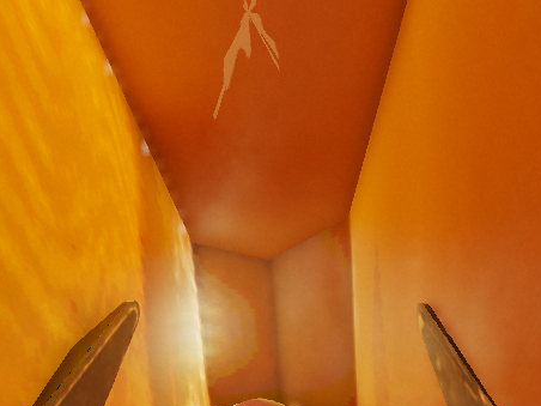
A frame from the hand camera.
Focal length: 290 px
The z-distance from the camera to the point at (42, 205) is 7 cm.
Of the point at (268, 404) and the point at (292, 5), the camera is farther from the point at (268, 404).
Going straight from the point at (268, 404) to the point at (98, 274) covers 16 cm.
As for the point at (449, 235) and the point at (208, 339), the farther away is the point at (208, 339).
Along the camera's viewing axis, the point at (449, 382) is 7 cm out.
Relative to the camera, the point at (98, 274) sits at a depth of 9 cm.
